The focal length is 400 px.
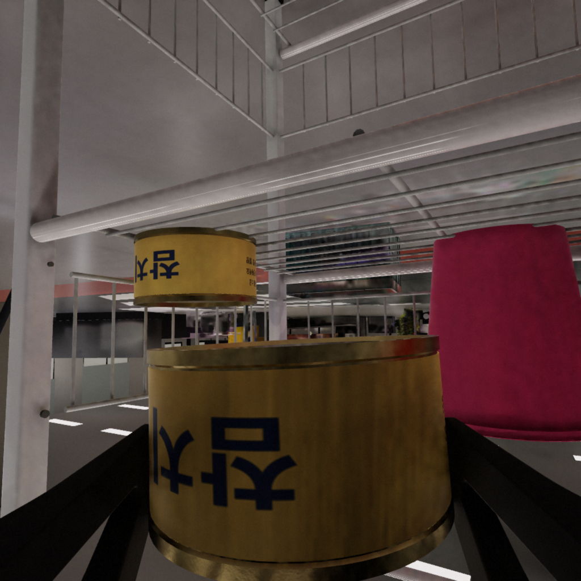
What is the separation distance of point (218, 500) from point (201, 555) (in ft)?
0.036

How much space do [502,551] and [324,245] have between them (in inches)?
7.88

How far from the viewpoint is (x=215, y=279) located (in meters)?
0.216

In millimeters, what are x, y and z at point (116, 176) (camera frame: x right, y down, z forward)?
(-435, -285, 988)

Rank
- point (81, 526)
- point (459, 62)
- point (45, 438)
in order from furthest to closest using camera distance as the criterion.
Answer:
point (459, 62) > point (45, 438) > point (81, 526)

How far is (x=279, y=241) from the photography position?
253 mm

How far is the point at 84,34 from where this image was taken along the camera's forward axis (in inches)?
20.26

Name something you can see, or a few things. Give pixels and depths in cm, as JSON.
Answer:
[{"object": "yellow tin", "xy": [344, 495], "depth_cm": 6.9}, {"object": "white wire rack", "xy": [259, 179], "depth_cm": 13.1}]

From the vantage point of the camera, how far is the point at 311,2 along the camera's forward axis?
468 millimetres

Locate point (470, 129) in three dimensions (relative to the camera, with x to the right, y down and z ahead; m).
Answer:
(0.045, -0.040, 0.099)

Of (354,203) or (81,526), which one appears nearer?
(81,526)

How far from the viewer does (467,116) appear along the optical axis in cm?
9.9

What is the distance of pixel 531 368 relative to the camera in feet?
0.691

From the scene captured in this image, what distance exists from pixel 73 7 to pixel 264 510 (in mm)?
604

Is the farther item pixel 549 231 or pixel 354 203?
pixel 549 231

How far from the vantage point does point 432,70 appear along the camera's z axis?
359mm

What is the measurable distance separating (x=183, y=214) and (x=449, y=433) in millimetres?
1319

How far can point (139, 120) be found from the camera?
72.5 cm
